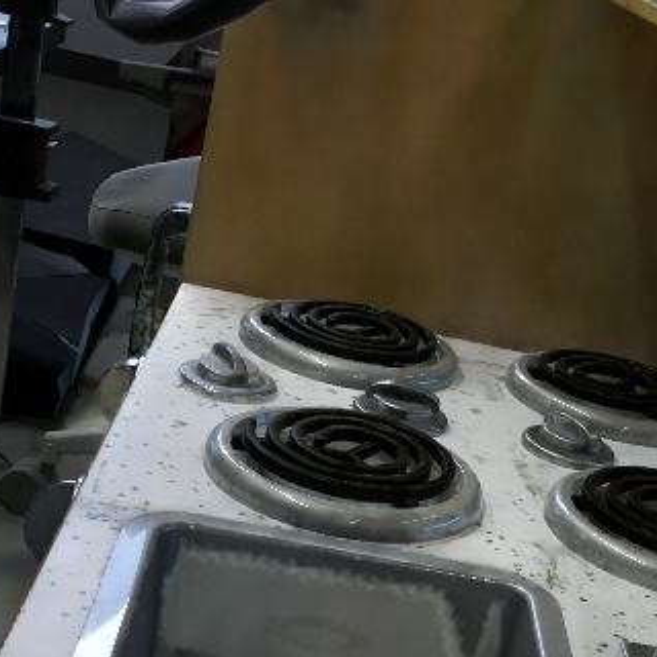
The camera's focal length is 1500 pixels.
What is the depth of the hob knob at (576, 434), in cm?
87.5
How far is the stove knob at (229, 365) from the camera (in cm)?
81.0
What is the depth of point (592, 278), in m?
0.989
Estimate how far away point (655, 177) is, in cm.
97.1
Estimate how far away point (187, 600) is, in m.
0.637
